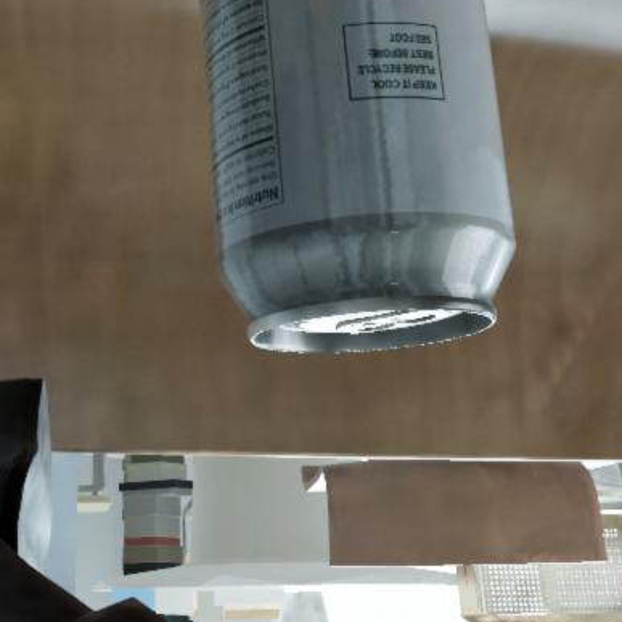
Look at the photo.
Q: Robot self-check: advance 3 cm in gripper direction; still short of the green white can near <373, 219>? (Y/N)
A: Y
Q: Which way should the end effector shift to line up with the surface at <555, 344>, left or right?
A: right
Q: Gripper needs to go left or right to reach the green white can near <373, 219>?
A: right
Q: Compute the distance along the gripper's forward axis from the finger tips to the surface at <555, 344>. Round it.
A: roughly 29 cm
